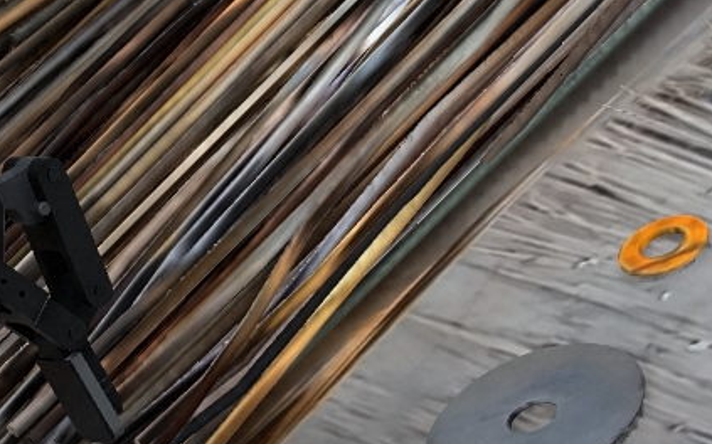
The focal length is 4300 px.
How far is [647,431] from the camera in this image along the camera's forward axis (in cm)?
168.9

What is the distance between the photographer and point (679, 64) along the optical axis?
1.924 m

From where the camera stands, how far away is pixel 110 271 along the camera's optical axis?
5.926ft

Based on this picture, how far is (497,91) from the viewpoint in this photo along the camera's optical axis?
188.1 cm

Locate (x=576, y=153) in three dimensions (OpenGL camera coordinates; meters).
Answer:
(0.097, 0.030, -1.891)

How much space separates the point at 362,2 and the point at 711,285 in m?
0.244

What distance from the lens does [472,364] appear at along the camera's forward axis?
177.7 centimetres

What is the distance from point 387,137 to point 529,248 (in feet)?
0.254

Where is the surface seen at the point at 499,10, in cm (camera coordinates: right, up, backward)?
(6.3, 9.3, -188.8)

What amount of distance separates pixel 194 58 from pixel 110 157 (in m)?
0.074

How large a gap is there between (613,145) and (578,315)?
0.131 metres

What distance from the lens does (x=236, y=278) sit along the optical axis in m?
1.805

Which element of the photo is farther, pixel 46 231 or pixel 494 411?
pixel 494 411

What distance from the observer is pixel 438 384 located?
1775mm

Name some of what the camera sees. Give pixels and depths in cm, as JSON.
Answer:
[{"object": "rod", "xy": [187, 61], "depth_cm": 192.4}, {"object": "orange washer", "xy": [648, 268], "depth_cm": 177.7}]

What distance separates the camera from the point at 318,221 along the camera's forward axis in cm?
182.3
